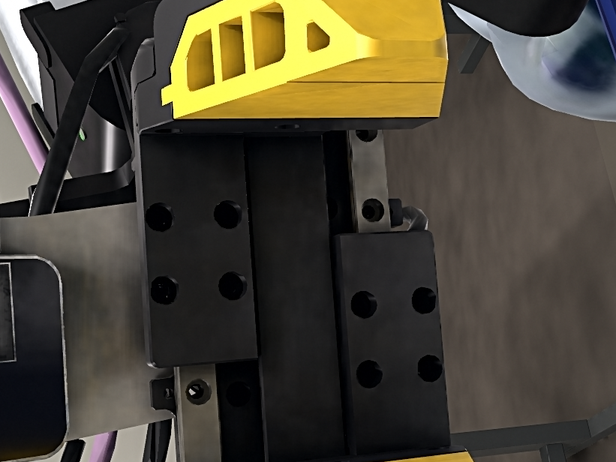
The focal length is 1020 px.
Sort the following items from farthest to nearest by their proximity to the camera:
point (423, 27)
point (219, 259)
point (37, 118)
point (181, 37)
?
point (37, 118) → point (219, 259) → point (181, 37) → point (423, 27)

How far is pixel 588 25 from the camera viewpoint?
1.263m

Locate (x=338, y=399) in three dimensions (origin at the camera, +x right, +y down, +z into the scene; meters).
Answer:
(0.007, 0.039, 0.234)

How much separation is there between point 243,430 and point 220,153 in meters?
0.065

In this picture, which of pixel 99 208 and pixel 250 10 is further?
pixel 99 208

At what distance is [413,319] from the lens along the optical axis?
9.34 inches

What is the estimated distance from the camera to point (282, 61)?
177mm

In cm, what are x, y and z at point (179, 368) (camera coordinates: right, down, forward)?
(-2.9, 3.1, 23.2)

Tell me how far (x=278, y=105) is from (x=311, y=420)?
0.250 feet

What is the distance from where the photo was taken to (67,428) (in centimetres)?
20.9

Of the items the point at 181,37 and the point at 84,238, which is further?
the point at 84,238

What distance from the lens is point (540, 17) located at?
44.4cm

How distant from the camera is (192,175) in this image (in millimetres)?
227

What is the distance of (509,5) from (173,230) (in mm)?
266

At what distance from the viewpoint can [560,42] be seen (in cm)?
129.7

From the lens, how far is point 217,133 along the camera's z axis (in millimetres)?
228

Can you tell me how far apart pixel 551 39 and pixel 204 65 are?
1170 millimetres

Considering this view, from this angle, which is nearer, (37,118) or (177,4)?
(177,4)

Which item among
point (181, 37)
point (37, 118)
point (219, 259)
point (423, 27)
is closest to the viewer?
point (423, 27)

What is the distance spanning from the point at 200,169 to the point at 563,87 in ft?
3.828

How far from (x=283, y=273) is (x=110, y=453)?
0.182 metres

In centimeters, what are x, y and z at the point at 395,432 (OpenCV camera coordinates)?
(2.0, 4.6, 23.3)

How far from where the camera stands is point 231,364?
9.48 inches
